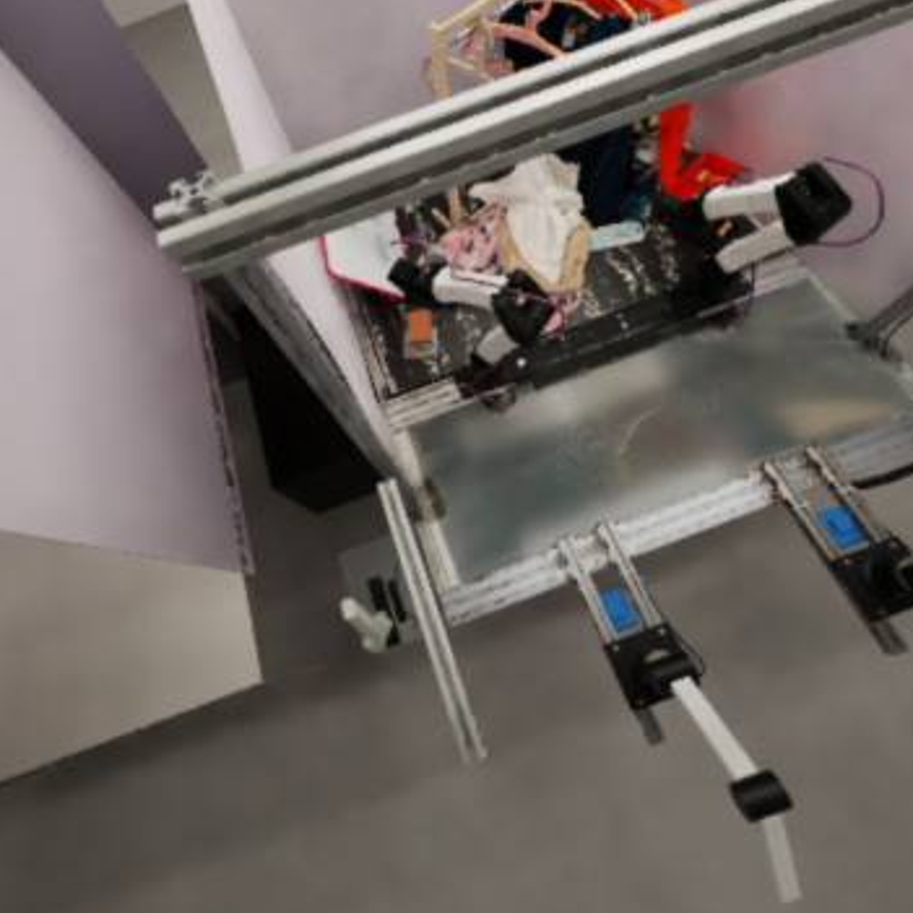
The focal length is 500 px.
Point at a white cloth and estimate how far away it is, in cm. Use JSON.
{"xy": [542, 191], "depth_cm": 137.8}
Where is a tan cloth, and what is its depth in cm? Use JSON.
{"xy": [576, 261], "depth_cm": 139.1}
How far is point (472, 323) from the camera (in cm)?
140.7
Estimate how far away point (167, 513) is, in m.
1.008
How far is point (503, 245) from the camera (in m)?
1.442
